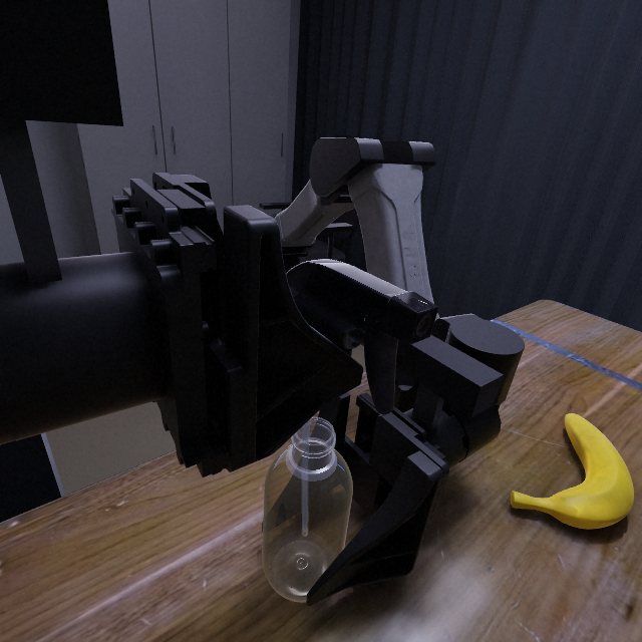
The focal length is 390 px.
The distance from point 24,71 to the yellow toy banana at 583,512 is 17.0 inches.
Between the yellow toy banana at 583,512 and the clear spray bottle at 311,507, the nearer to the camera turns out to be the clear spray bottle.
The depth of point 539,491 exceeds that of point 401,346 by 3.6 inches.
